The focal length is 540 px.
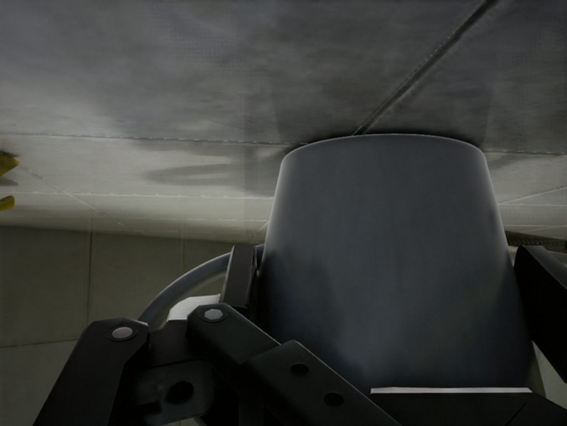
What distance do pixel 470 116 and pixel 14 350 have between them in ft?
1.358

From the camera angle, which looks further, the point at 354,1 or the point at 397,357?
the point at 397,357

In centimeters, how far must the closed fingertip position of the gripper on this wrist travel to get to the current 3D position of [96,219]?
26.3

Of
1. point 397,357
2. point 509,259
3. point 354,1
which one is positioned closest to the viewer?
point 354,1

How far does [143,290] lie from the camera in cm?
52.6

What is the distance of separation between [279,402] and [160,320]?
9.1 cm

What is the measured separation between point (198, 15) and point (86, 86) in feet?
0.136

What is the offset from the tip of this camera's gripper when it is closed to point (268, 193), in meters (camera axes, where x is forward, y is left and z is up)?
(0.080, 0.037, 0.024)

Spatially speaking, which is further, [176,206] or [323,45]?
[176,206]

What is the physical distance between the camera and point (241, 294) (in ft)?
0.424

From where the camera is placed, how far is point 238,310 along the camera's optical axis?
124mm

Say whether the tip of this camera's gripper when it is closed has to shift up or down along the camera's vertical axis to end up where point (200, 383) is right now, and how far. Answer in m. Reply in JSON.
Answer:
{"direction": "down", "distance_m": 0.021}

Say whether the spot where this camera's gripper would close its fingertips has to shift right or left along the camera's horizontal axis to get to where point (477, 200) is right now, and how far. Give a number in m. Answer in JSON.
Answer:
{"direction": "right", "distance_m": 0.021}

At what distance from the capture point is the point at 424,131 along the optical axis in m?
0.143

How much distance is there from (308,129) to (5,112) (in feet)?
0.245

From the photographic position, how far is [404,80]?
107 millimetres

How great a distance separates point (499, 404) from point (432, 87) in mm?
62

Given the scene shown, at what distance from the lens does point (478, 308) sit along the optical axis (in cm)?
13.0

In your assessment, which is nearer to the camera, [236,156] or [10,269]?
[236,156]

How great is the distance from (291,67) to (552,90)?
55 millimetres

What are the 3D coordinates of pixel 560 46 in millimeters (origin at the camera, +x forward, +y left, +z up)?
(90, -46, 28)

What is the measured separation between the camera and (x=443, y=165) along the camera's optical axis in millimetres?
140

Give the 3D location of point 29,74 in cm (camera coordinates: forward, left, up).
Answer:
(10.4, 4.9, 2.7)

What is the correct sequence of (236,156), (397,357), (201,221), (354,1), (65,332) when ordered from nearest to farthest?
(354,1)
(397,357)
(236,156)
(201,221)
(65,332)

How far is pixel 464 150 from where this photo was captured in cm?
14.6

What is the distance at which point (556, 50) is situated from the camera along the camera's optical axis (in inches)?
3.61

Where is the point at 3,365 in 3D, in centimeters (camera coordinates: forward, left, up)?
(41.9, 21.7, -11.9)
